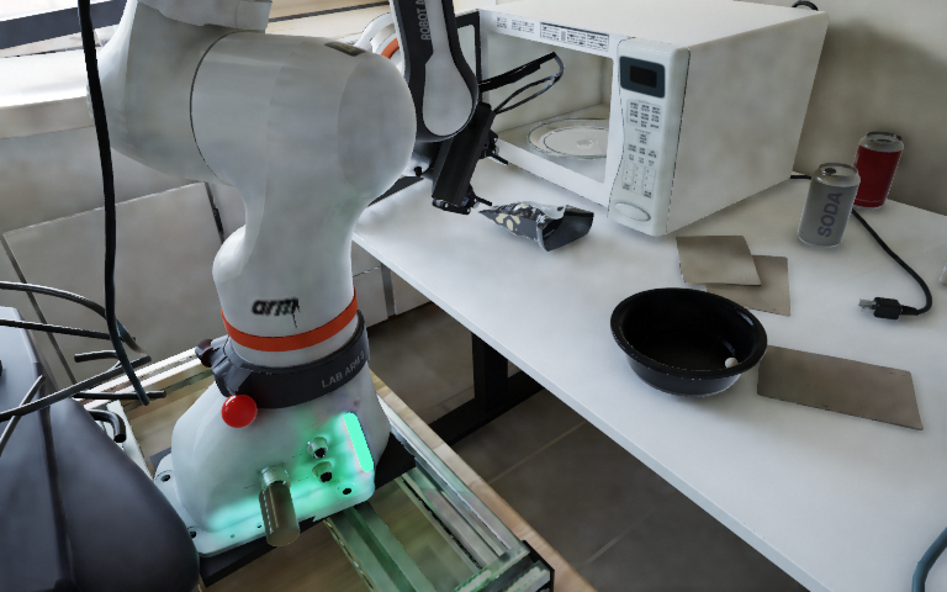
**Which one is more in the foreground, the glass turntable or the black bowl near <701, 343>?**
the black bowl

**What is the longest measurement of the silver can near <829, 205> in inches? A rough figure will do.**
5 inches

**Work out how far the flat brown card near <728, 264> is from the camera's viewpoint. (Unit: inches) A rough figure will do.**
38 inches

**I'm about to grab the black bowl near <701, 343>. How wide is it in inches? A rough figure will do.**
7 inches

